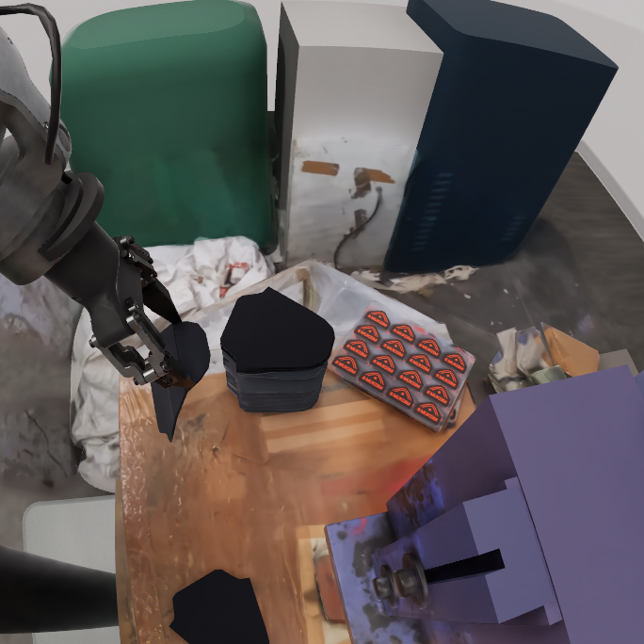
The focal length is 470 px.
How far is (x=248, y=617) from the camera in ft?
1.486

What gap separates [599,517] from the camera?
16.1 cm

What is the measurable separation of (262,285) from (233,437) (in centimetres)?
67.0

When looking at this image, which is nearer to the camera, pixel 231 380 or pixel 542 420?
pixel 542 420

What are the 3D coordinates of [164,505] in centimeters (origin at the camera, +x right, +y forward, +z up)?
(-19.5, 52.0, -21.9)

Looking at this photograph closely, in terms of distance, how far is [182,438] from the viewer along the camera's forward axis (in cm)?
57.0

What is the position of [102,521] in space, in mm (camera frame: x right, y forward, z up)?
(-583, 1060, -509)

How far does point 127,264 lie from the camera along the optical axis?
33.3cm

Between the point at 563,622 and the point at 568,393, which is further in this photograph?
the point at 568,393

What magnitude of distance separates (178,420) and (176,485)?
0.285ft

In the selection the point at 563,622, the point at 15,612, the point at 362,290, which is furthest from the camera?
the point at 362,290

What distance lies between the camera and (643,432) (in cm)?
18.5

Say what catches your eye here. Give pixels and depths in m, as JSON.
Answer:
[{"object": "black fabric cutout", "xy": [233, 610], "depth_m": 0.456}, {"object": "orange-brown scrap", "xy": [566, 351], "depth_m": 0.763}, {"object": "orange logo sheet", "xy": [362, 355], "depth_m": 0.648}, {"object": "purple press machine", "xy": [523, 549], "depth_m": 0.154}]

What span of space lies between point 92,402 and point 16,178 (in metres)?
1.332

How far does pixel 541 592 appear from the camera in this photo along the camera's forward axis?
144mm

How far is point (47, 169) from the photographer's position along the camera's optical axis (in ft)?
0.670

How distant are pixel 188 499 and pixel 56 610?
31.7 cm

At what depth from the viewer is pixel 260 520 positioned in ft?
1.713
